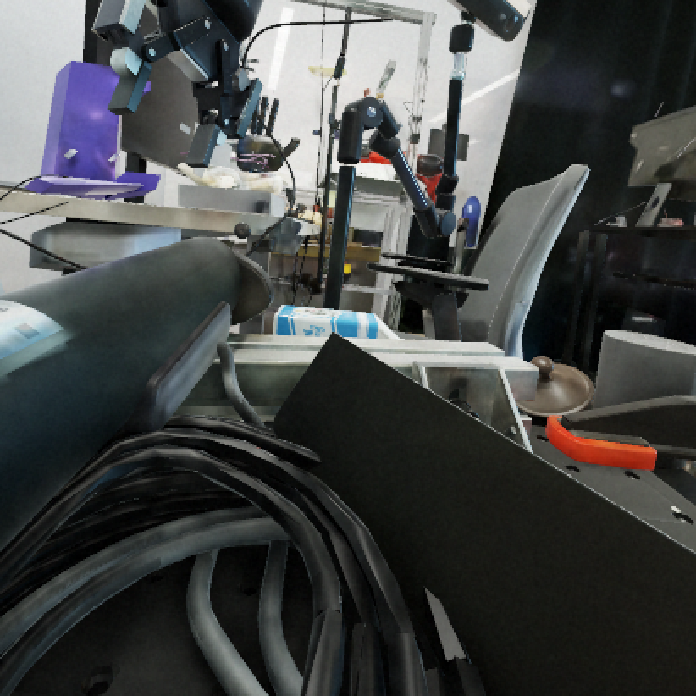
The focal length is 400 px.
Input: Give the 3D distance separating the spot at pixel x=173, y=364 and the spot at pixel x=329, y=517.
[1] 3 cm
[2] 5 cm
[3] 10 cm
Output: 2
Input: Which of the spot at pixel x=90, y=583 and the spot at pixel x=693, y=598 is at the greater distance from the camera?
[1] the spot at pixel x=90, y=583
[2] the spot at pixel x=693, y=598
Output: 1
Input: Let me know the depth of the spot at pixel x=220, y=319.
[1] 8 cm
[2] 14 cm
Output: 2
